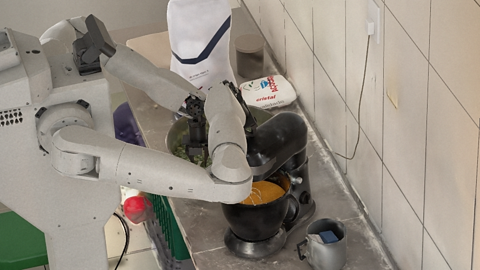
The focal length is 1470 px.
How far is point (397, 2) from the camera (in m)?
3.971
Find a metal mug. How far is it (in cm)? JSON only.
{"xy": [327, 258], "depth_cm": 441.8}
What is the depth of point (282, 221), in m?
4.504
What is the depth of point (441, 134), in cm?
383.4
